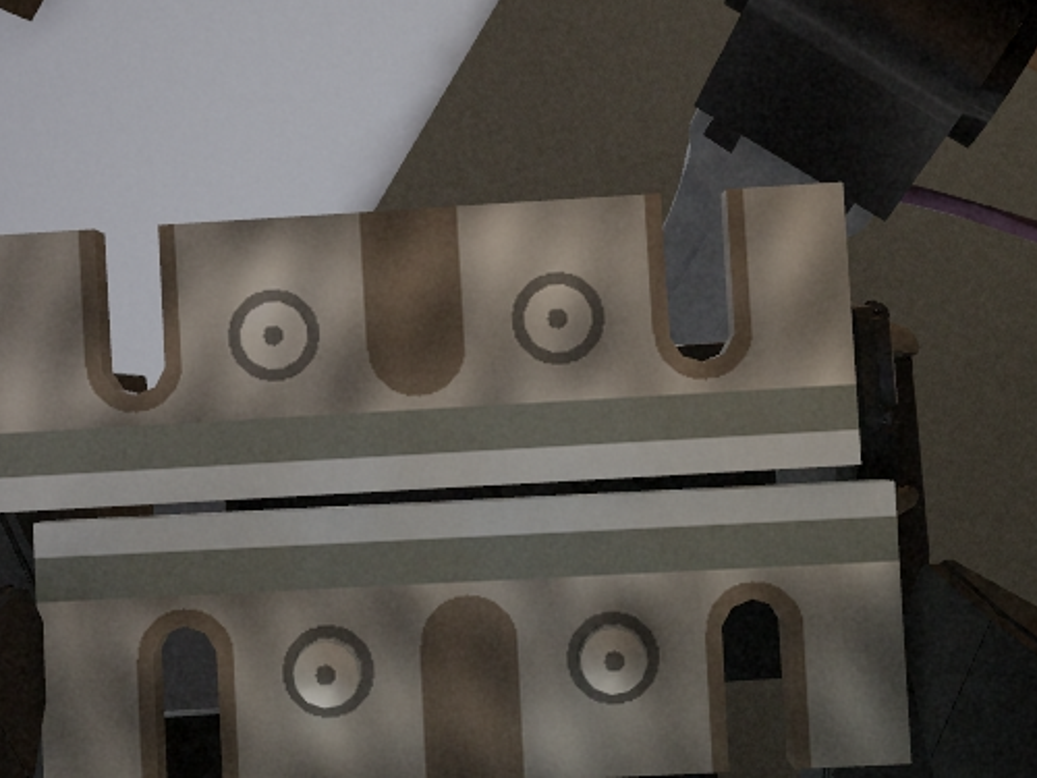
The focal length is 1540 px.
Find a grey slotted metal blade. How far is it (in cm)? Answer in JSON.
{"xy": [643, 596], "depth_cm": 15.1}
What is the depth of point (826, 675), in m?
0.15
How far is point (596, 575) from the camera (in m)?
0.15
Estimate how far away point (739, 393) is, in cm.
15.0
